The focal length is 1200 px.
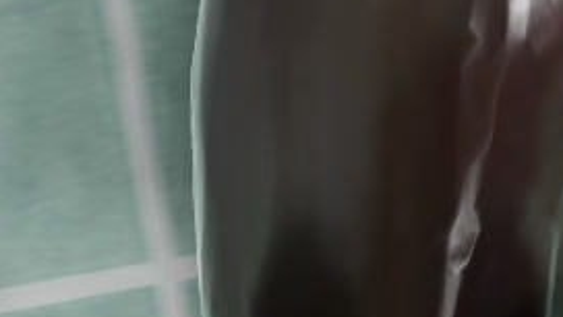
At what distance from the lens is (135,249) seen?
151 mm

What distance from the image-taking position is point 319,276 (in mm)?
110

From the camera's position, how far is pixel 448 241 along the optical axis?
0.107 metres

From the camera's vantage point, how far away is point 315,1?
10.8 cm

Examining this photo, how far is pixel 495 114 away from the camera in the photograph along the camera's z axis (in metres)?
0.107

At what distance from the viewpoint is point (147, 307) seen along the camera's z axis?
0.497 ft

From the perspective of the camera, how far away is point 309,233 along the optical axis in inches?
4.34

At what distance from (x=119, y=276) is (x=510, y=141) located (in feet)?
0.202

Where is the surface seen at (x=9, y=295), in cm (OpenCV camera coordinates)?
(-3.4, 1.7, 15.2)

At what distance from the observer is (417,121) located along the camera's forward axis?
10.6 centimetres

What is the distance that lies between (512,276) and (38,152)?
0.218 feet

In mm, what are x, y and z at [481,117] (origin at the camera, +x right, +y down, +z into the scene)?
(18, -4, 107)

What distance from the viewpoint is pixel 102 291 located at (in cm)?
15.1

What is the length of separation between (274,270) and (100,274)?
43 millimetres

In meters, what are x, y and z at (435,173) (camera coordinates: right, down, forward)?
(0.014, 0.001, 0.106)
